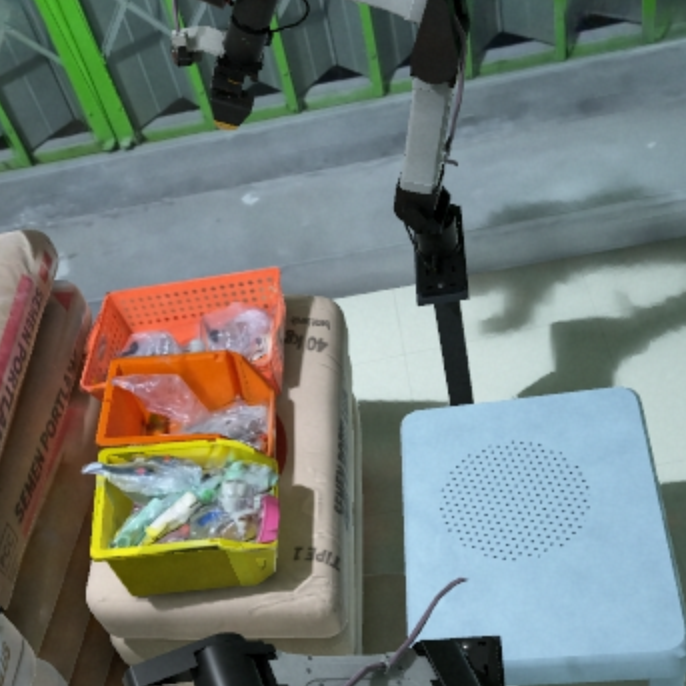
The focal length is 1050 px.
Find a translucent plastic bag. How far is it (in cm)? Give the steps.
Pixel: (149, 393)
Edge pixels: (112, 376), (207, 408)
Apparent size = √((207 - 112)² + (408 - 376)²) = 100 px
Physical size ≈ 15.0 cm
Depth = focal length × physical size / apparent size = 1050 × 15.0 / 100 = 157.5 cm
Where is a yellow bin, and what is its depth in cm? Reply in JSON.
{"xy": [217, 565], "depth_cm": 135.3}
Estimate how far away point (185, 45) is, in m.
1.458
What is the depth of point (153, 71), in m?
2.424
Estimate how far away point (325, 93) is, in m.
2.439
